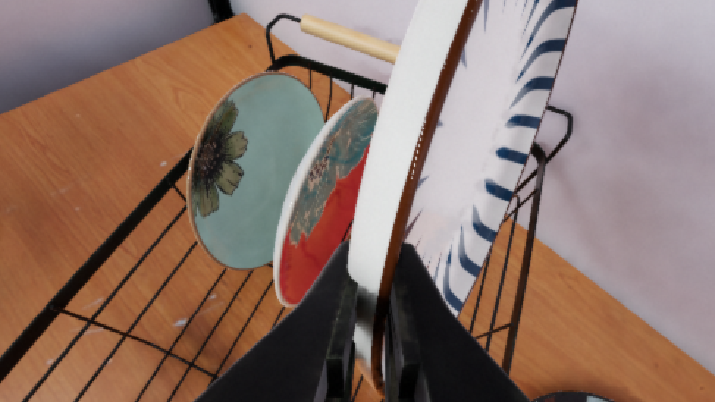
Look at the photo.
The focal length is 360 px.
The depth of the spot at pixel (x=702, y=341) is 386 millimeters.
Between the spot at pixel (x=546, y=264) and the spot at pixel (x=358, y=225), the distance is 464 millimeters.
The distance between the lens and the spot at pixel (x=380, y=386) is 96 millimeters.
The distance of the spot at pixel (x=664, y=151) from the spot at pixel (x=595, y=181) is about 73 millimeters.
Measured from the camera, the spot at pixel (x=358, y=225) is 72 millimeters away.
